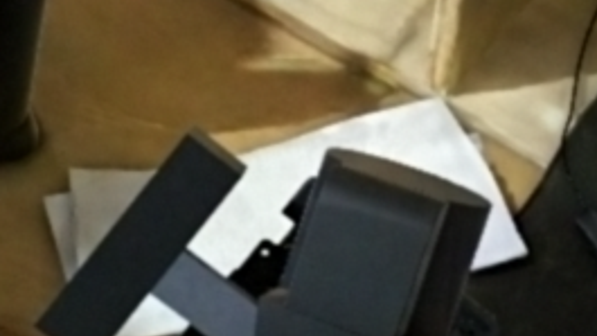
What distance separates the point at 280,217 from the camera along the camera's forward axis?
865 mm

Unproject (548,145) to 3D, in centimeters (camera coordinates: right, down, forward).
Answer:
(17.6, -1.6, 89.3)

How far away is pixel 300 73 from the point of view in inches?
37.48

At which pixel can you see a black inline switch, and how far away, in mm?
[595,231], 838 mm

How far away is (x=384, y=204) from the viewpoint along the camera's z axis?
375 mm

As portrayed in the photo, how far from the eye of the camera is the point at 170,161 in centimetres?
46.5

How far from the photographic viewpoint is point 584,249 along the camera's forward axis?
857 mm

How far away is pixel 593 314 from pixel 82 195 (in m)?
0.346

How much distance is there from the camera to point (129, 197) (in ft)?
2.859

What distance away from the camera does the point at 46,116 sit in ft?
3.035

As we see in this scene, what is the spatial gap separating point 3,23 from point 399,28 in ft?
0.980

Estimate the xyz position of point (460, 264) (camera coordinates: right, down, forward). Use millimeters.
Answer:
(51, 30, 399)

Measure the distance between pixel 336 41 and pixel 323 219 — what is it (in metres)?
0.586

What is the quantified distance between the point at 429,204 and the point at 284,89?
573 millimetres

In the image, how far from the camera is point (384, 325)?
37.6 centimetres
